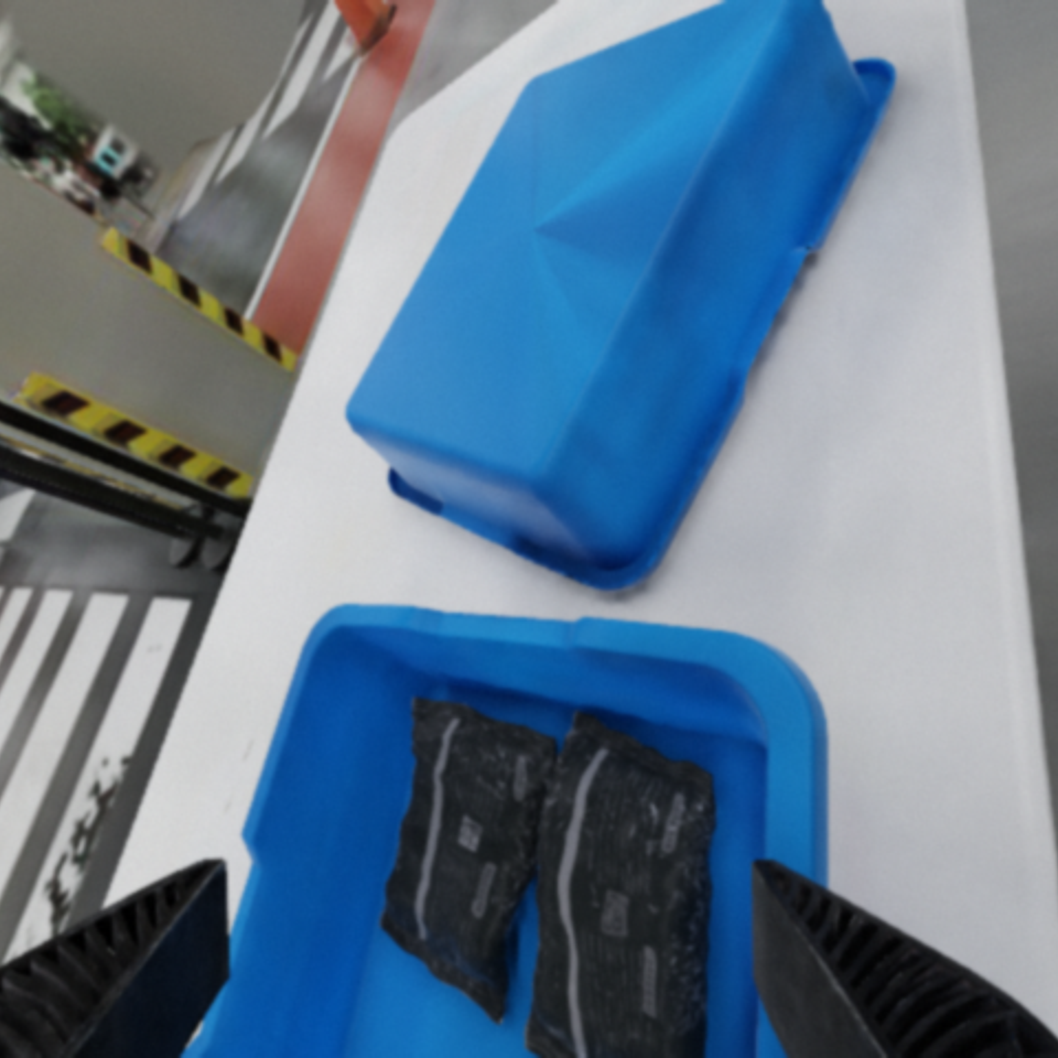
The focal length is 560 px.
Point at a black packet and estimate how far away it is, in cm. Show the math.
Pixel: (624, 948)
Edge pixels: (538, 882), (711, 890)
Span in the image = √((711 - 538)² + (890 - 882)²) = 173 px
True span ≈ 6.5 cm
Distance = focal length · true span / span in the image = 560 · 6.5 / 173 = 21.0 cm
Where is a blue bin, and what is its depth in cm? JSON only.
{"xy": [627, 190], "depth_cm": 27.1}
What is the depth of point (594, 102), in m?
0.319
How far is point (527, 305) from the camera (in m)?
0.284
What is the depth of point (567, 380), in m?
0.246
